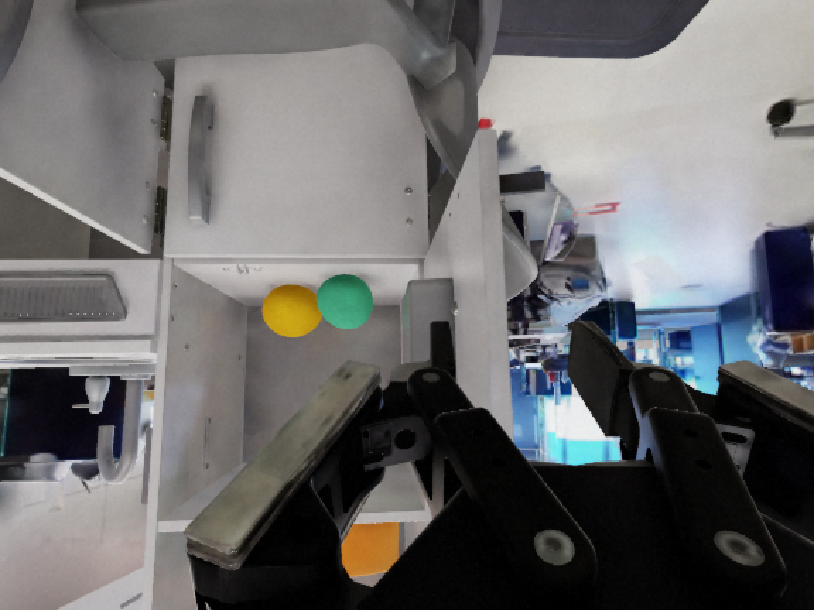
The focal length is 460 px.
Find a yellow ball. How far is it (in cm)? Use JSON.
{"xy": [293, 317], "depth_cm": 52.4}
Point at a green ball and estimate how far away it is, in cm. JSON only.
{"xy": [334, 301], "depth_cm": 47.6}
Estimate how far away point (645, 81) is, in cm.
143.4
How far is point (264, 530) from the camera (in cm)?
7.3
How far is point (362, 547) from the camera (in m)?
0.434
